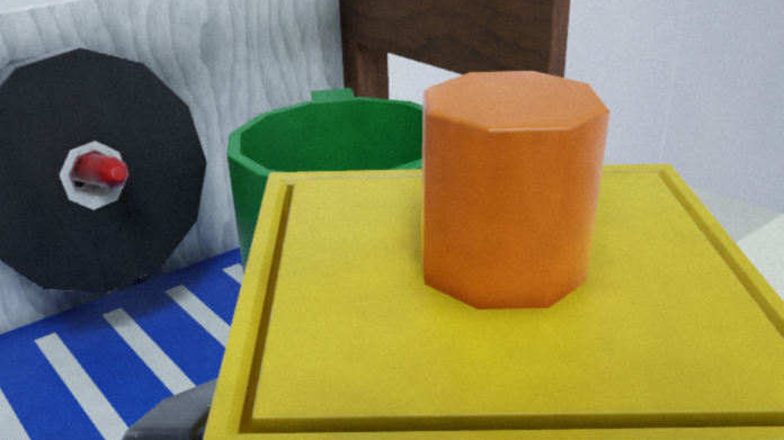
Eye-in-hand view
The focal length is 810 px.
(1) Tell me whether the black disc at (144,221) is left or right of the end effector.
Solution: Left.
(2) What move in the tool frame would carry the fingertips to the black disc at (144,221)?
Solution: 72 millimetres to the left, 24 millimetres down, 110 millimetres forward.
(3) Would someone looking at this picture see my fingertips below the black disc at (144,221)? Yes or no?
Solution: Yes.
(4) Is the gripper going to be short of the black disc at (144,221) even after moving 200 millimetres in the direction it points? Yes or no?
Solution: No.
